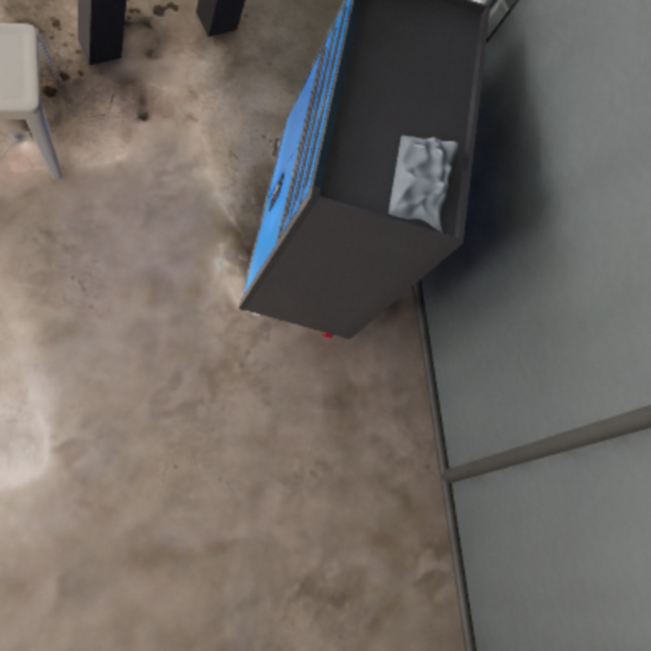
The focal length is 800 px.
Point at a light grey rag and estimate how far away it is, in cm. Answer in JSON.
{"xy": [424, 185], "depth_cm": 202.5}
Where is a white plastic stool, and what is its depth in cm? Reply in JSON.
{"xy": [9, 68], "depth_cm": 254.5}
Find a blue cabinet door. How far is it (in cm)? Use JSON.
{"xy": [266, 226], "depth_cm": 263.0}
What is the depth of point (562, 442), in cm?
206.6
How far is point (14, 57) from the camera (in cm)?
256.6
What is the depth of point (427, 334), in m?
2.94
